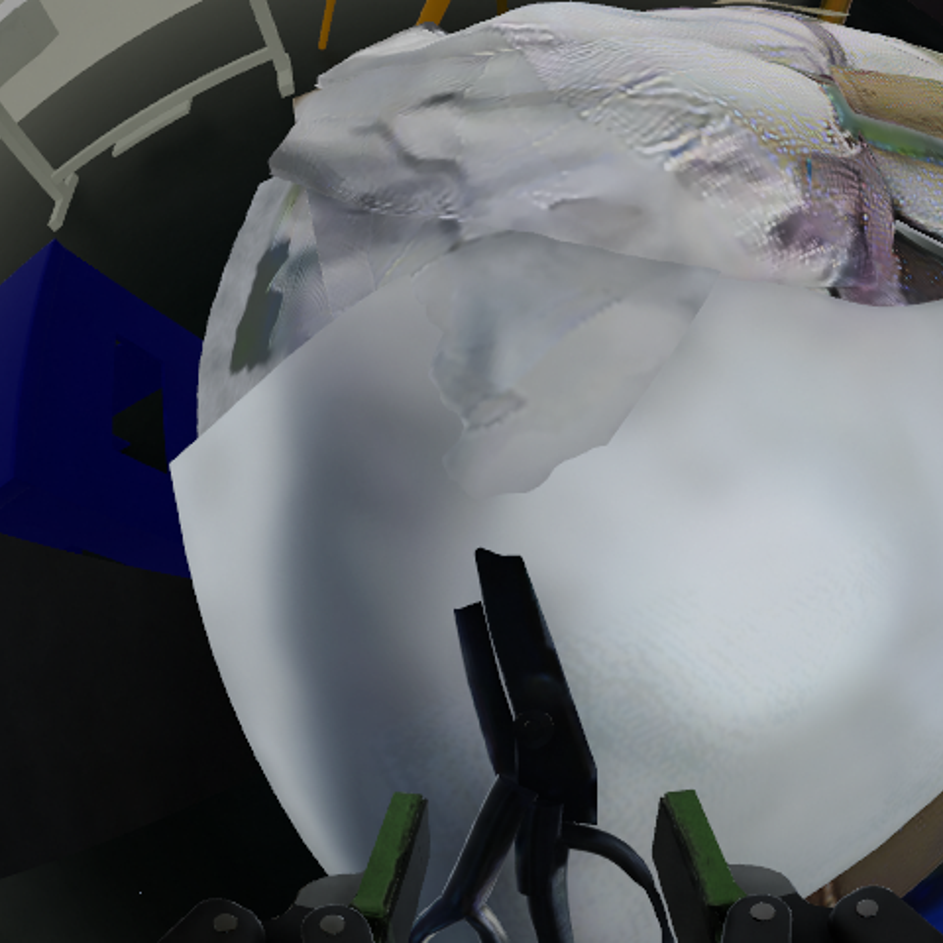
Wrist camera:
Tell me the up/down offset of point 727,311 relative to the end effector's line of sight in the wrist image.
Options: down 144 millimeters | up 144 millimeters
up 144 millimeters
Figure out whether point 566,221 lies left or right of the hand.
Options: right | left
right
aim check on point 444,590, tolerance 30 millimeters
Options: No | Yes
No
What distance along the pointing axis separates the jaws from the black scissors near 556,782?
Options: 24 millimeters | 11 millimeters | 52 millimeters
24 millimeters
